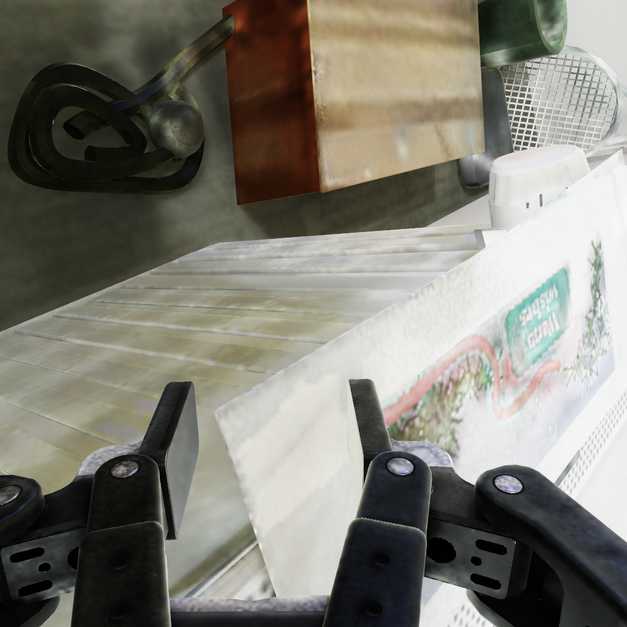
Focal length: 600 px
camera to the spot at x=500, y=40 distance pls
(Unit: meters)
The camera is 1.143m from the spot at x=500, y=40.
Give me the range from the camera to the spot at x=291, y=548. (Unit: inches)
I'd estimate 6.3in.
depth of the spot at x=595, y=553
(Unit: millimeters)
It's about 92mm away.
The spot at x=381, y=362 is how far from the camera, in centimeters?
The camera is 18.4cm from the spot at x=381, y=362.
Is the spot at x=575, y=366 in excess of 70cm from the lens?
nope
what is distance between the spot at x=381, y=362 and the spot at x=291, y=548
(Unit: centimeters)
About 6.0cm apart.
